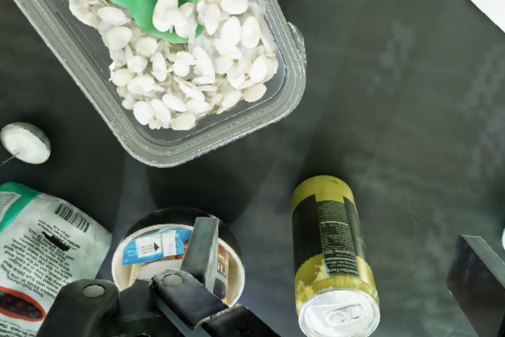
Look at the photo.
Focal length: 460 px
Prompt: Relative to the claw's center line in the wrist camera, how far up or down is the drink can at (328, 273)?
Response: 3.3 in down

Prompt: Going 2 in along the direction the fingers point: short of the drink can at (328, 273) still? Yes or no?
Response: Yes

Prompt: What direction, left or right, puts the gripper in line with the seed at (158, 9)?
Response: Left

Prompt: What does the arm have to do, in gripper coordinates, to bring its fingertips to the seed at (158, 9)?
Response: 3.7 in left, 3.0 in up, 6.4 in forward

